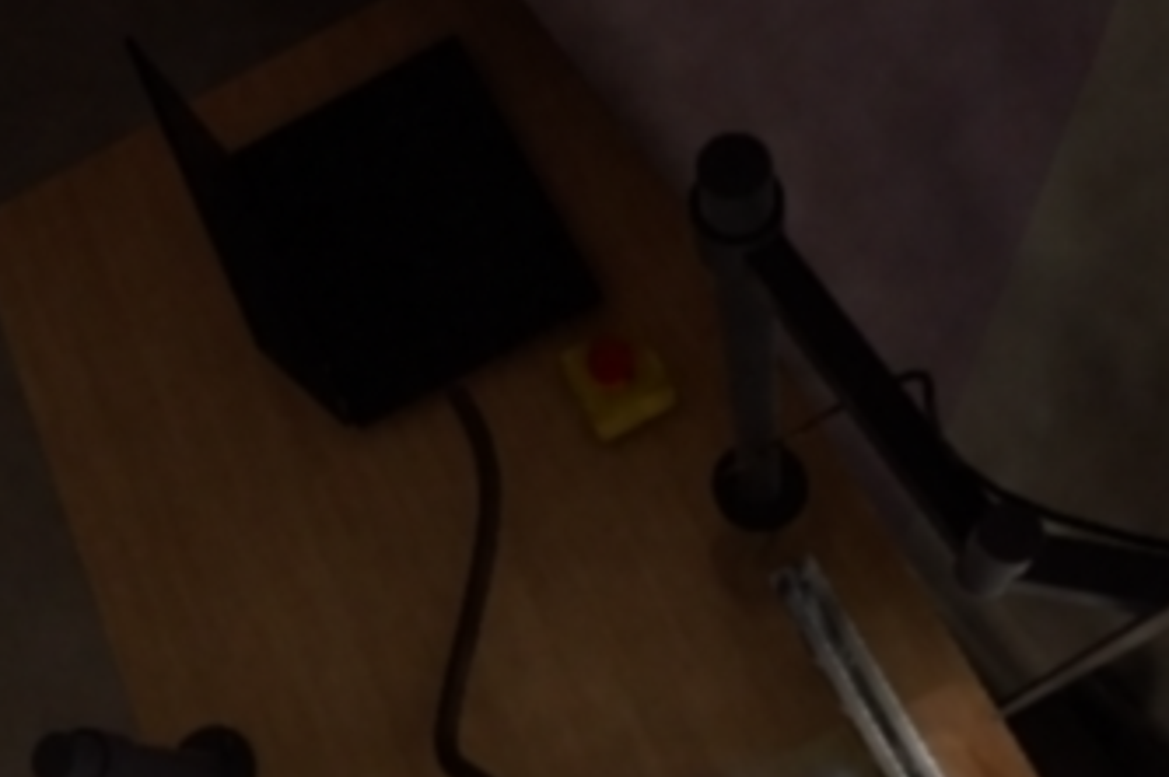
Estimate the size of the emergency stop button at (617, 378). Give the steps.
Actual span ≈ 7.1 cm
Edges: (578, 398), (657, 358)
Apparent span = √((657 − 578)² + (398 − 358)²) = 89 px
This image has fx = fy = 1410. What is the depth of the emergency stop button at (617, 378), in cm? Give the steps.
Depth = focal length × actual span ÷ apparent span = 1410 × 7.1 ÷ 89 = 112.5 cm
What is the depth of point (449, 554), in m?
1.16
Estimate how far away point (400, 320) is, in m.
1.22
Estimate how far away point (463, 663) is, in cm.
111.9
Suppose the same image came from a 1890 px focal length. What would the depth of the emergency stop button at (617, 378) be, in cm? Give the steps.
Depth = focal length × actual span ÷ apparent span = 1890 × 7.1 ÷ 89 = 150.8 cm
